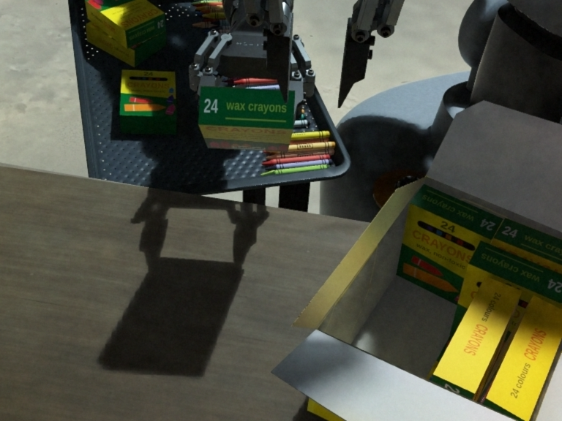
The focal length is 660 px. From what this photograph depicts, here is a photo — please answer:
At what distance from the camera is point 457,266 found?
0.537m

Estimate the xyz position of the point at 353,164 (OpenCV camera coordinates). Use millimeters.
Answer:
(105, -67, 960)

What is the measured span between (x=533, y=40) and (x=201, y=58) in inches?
16.22

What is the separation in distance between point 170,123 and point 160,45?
0.181 m

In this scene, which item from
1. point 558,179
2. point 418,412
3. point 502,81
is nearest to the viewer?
point 418,412

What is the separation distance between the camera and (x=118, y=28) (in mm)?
880

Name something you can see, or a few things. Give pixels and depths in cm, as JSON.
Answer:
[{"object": "crayon box", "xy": [233, 107], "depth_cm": 47.5}, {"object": "crayon boxes", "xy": [534, 240], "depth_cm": 49.4}]

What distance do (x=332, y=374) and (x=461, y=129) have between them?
26.9 centimetres

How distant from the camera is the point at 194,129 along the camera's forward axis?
847 mm

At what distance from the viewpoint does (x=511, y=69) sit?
2.660 feet

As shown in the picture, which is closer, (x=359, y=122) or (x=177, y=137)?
(x=177, y=137)

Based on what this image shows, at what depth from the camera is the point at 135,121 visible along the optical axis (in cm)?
81.5

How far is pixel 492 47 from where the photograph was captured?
83.9 cm

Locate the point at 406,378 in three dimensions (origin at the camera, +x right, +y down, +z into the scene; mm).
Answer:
(76, 101, 400)

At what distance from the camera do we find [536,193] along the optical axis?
51.8cm

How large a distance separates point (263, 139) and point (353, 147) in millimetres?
486

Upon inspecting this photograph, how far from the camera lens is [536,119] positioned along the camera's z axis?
1.771 ft

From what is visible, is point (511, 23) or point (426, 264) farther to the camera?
point (511, 23)
